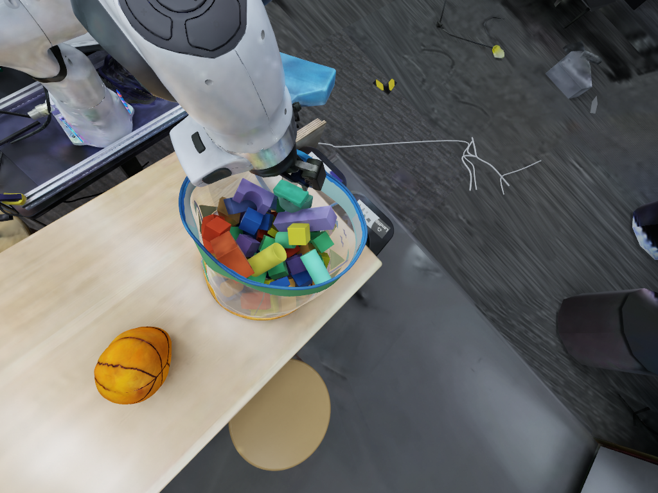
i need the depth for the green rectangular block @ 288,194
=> About 24.1 in.
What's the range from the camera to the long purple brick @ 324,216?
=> About 23.4 in.
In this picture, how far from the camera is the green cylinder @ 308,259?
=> About 23.9 in.
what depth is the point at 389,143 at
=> About 85.9 in.
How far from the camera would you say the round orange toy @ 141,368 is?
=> About 21.2 in.
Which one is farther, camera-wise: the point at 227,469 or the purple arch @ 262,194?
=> The point at 227,469.
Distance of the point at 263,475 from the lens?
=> About 58.3 in.
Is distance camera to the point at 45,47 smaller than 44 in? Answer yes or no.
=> Yes.
